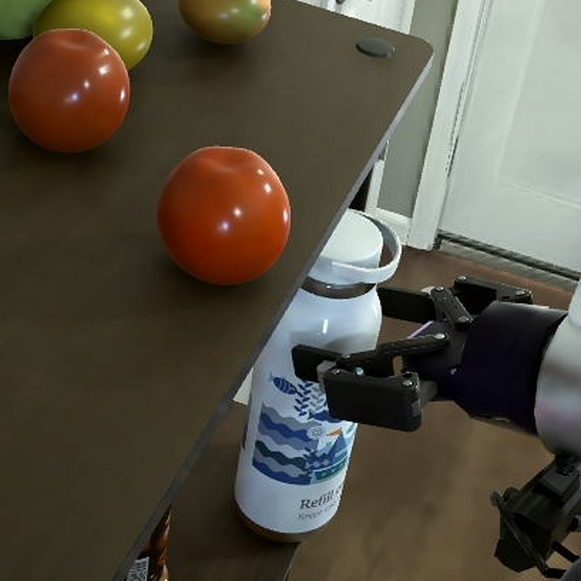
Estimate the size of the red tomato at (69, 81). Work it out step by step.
True size ≈ 5.8 cm
Endpoints: (69, 28), (69, 152)
Size in pixels = 152 - 28 = 124 px
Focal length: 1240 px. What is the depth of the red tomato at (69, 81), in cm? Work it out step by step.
Distance = focal length · true size / size in pixels = 1240 · 5.8 / 124 = 58.0 cm
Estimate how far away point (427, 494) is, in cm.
251.9
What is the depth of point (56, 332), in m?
0.503
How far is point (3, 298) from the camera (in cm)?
51.2
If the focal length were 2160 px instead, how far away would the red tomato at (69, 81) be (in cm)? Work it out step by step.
Distance = focal length · true size / size in pixels = 2160 · 5.8 / 124 = 101.0 cm
